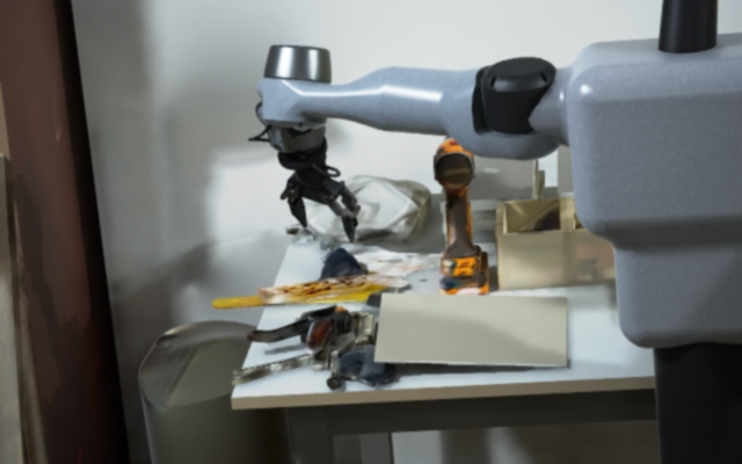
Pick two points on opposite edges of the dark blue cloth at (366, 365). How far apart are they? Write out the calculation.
Physical size ≈ 8.2 cm
Edges: (338, 365), (395, 365)
Size in pixels = 395 − 338 = 57 px
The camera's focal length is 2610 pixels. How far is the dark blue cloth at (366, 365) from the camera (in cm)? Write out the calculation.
Distance = focal length × physical size / size in pixels = 2610 × 8.2 / 57 = 375.5 cm
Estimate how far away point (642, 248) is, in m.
3.327
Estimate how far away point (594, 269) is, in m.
3.947
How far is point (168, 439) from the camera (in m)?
4.373
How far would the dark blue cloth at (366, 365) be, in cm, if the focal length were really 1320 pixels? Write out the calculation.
Distance = focal length × physical size / size in pixels = 1320 × 8.2 / 57 = 189.9 cm
